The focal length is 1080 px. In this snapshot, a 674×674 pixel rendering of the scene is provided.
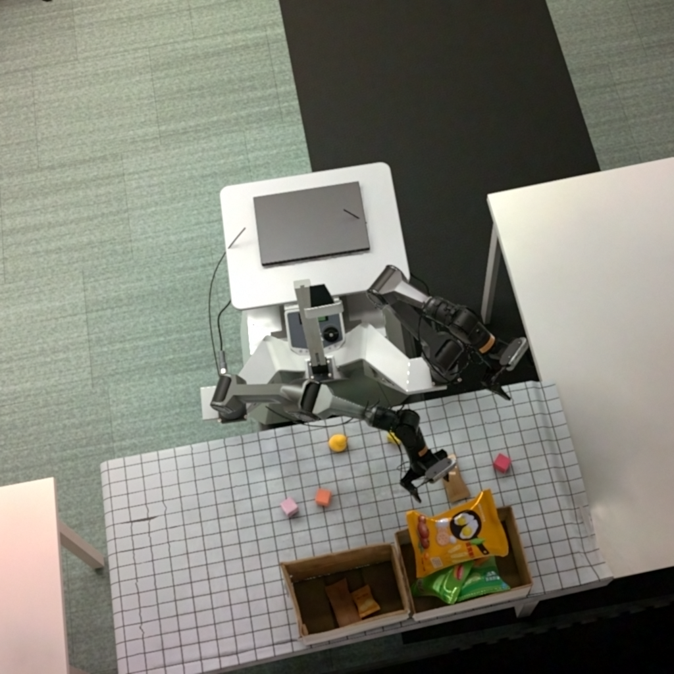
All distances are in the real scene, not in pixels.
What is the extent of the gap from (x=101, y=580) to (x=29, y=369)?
84.8cm

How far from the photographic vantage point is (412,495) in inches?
110.35

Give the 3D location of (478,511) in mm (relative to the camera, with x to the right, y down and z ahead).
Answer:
(349, 430, 2651)

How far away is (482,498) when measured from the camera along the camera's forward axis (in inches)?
105.00

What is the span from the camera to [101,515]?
3747mm

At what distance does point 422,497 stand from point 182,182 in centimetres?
191.4

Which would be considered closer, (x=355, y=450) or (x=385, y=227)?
(x=355, y=450)

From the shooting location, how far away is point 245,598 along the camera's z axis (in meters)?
2.831

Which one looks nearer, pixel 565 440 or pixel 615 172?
pixel 565 440

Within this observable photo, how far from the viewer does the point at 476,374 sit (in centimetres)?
386.4

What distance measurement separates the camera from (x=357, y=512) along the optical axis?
290.3 cm

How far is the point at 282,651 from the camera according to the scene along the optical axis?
276.8 cm

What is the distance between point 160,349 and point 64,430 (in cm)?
45.0

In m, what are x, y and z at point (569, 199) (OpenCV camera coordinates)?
(0.705, -0.417, 3.272)

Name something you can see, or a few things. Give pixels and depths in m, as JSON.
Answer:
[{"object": "brown packet", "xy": [345, 617], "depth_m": 2.774}, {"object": "brown cardboard box", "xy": [388, 596], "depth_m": 2.800}, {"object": "small yellow packet", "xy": [366, 607], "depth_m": 2.777}, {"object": "yellow snack bag", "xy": [456, 541], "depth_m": 2.646}]

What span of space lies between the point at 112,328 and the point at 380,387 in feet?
3.886

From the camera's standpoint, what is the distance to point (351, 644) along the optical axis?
351.8cm
